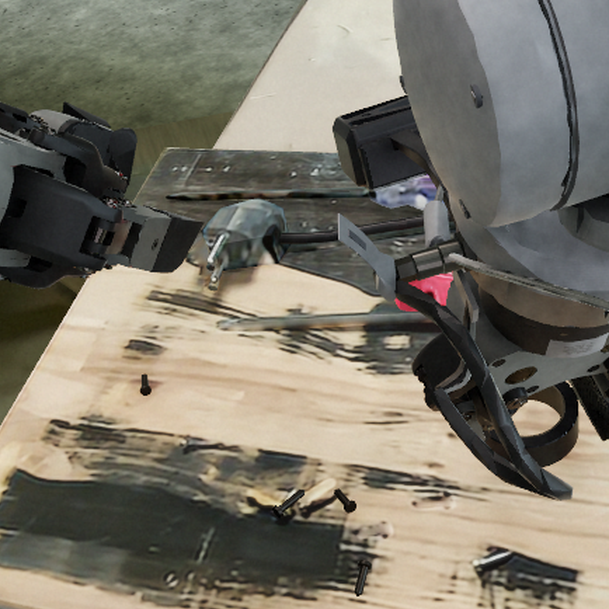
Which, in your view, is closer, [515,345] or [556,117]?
[556,117]

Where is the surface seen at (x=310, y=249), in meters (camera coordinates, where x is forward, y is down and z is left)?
(0.626, -0.034, -0.004)

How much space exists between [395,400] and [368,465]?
0.138ft

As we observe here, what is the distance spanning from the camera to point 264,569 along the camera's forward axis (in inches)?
18.66

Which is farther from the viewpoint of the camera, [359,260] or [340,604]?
[359,260]

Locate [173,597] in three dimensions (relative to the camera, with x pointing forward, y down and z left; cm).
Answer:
(47.2, 13.5, 6.1)

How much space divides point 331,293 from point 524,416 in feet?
0.458

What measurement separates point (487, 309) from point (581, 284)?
0.237 feet

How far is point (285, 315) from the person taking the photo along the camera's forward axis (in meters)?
0.590

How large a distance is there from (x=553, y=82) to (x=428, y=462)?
0.300m

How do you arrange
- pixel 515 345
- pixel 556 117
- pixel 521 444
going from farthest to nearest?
pixel 515 345
pixel 521 444
pixel 556 117

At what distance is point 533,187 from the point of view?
0.795ft

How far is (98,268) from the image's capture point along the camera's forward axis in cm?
31.3

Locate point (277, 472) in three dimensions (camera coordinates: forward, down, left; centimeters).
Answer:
(51.2, 8.4, 1.4)

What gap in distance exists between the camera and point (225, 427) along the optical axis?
538 millimetres

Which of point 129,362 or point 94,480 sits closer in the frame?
point 94,480

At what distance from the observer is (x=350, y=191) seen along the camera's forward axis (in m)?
0.640

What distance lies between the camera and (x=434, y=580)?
1.494 feet

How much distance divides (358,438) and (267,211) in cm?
16.4

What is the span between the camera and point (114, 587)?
0.481 meters

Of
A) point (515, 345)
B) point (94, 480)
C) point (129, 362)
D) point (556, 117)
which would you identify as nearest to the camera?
point (556, 117)

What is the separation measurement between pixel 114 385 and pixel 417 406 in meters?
0.171

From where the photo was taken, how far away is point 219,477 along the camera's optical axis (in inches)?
20.29
